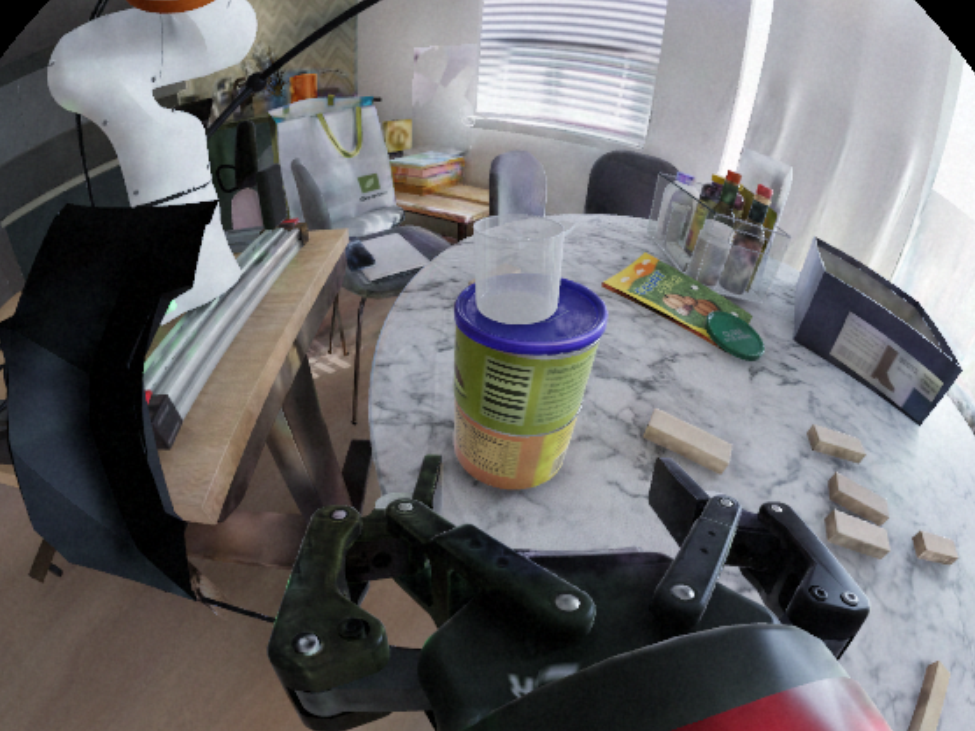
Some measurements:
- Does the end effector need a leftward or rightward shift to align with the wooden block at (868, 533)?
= right
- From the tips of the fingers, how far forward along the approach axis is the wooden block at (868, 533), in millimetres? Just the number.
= 28
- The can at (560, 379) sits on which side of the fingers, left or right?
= right
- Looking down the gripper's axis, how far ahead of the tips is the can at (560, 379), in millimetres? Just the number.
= 48
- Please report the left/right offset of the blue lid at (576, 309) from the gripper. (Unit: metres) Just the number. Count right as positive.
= 0.026
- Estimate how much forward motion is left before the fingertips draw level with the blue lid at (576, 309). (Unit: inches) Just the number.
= 2.8
